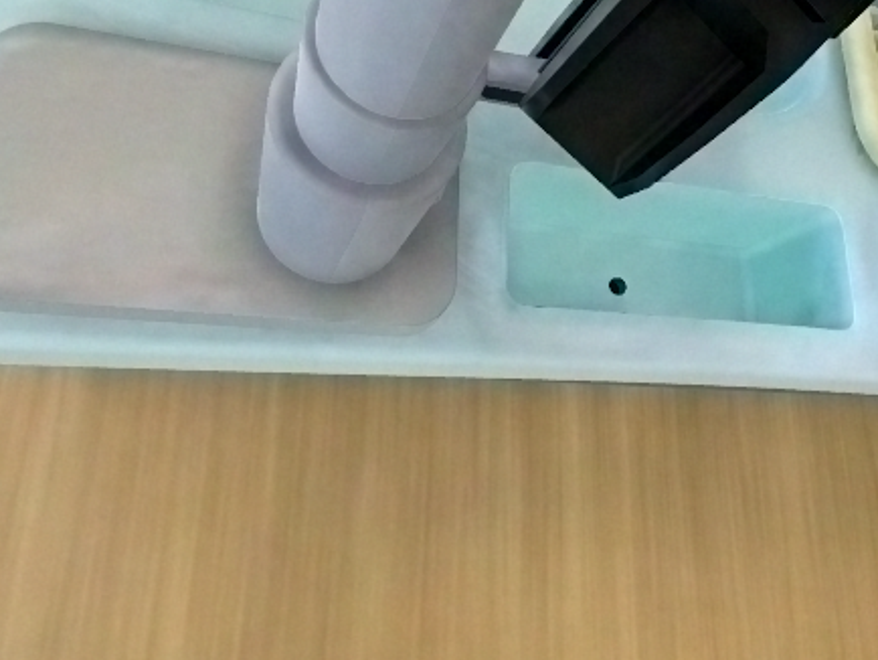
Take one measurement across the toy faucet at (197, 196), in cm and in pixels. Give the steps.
True size ≈ 5.2 cm
Endpoints: (190, 323), (207, 50)
Apparent size = √((207 − 190)² + (323 − 50)²) = 274 px
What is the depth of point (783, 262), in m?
0.211
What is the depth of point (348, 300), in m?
0.134
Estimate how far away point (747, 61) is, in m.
0.107
